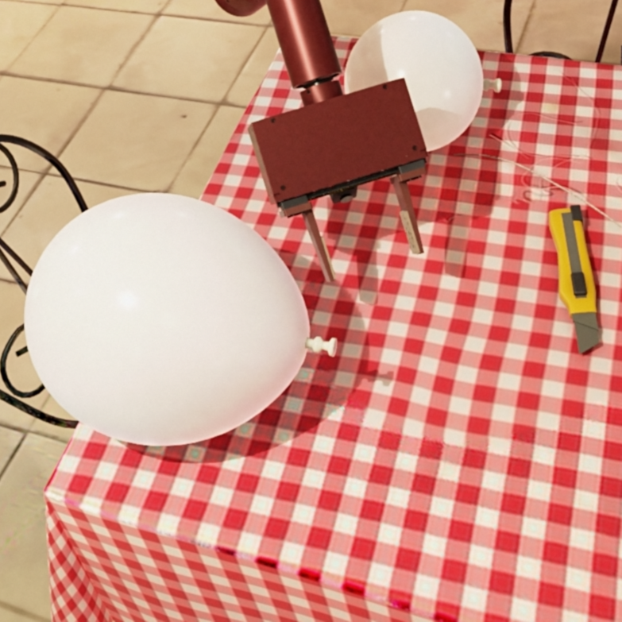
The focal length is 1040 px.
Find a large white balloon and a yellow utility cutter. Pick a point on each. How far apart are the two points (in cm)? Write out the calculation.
Large white balloon: pixel (176, 364), depth ≈ 78.5 cm
Yellow utility cutter: pixel (573, 249), depth ≈ 97.9 cm
Gap in the image plane ≈ 37.4 cm
Depth gap = 97.9 - 78.5 = 19.4 cm
Total distance = √(gap in the image plane² + depth gap²) = √(37.4² + 19.4²) = 42.1 cm
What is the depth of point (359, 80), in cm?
105.9
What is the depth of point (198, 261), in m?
0.801
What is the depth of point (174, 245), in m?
0.805
